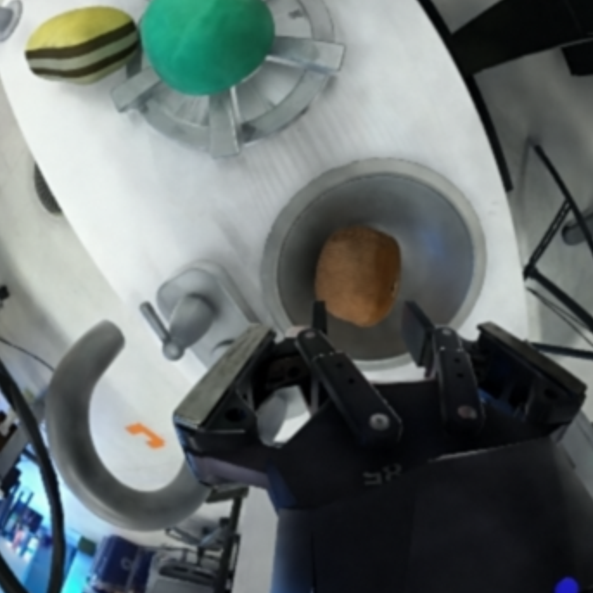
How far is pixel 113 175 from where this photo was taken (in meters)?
0.180

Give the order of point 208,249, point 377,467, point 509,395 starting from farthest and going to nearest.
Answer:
point 208,249 > point 509,395 > point 377,467

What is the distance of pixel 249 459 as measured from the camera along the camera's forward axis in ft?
0.249

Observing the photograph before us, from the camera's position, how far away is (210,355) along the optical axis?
22.8cm

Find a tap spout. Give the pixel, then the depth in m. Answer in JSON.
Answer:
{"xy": [75, 457], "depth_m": 0.080}

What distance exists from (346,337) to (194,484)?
17.0 centimetres

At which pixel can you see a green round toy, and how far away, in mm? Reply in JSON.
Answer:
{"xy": [191, 42], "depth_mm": 84}

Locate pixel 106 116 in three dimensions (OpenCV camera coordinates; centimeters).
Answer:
(-13.4, -12.4, 15.9)

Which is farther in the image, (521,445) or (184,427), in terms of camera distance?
(184,427)

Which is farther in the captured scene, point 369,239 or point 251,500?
point 251,500

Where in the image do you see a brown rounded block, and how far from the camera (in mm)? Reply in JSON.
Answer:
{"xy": [367, 275], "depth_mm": 192}

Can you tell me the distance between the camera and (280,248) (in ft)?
0.651

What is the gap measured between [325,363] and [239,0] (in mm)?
144

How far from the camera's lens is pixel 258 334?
0.116 meters

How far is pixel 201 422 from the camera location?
2.88 inches

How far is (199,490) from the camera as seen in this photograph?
0.407 feet

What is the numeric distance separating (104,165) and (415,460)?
0.242m

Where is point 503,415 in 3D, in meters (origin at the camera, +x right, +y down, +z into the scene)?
(0.065, 0.038, 0.076)

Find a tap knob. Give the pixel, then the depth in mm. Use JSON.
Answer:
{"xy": [187, 332], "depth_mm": 177}

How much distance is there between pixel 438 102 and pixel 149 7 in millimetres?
167

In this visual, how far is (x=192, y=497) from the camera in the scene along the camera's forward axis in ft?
0.387
